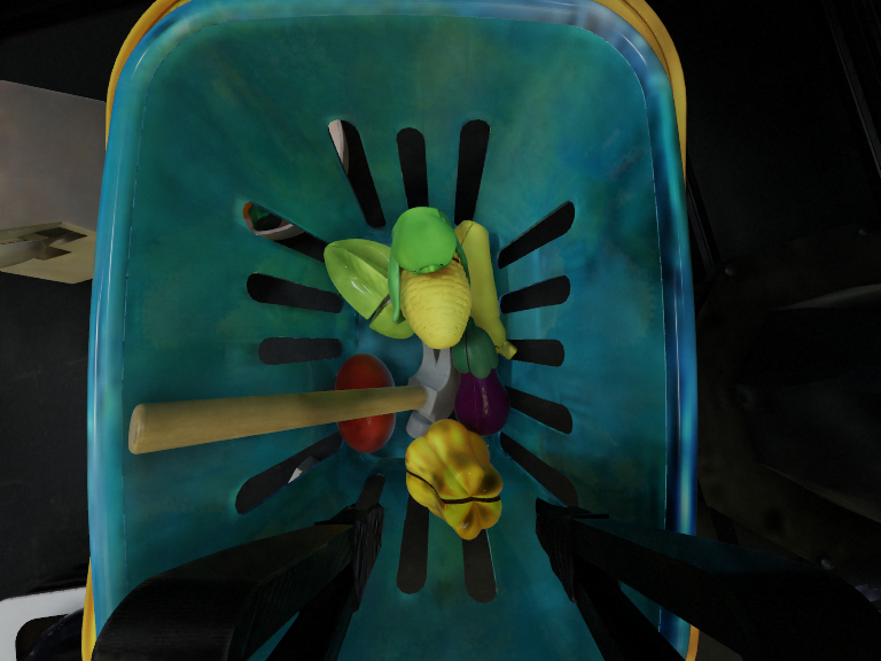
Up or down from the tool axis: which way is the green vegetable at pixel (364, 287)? Up
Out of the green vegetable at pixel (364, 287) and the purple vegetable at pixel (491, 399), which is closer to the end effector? The purple vegetable
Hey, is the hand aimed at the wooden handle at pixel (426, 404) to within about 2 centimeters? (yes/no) No
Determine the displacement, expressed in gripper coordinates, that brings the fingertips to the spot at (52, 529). 29.3 centimeters to the left; 7.0 centimeters down; 9.8 centimeters forward
